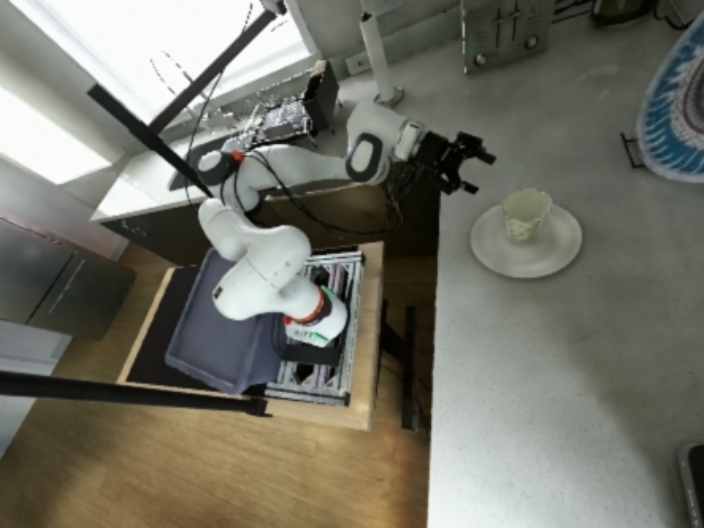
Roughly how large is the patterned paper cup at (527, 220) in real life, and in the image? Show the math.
Physical span ≈ 12.1 cm
Edge pixels: (527, 188), (527, 241)
Apparent span = 241 - 188 = 53 px
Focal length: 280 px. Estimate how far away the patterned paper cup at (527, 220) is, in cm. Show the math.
Distance = focal length × physical span / apparent span = 280 × 12.1 / 53 = 63.9 cm
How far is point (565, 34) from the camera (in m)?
0.944
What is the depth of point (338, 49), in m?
1.327
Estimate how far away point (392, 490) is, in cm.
130.9
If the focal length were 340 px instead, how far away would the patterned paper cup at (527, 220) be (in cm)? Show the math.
Distance = focal length × physical span / apparent span = 340 × 12.1 / 53 = 77.6 cm
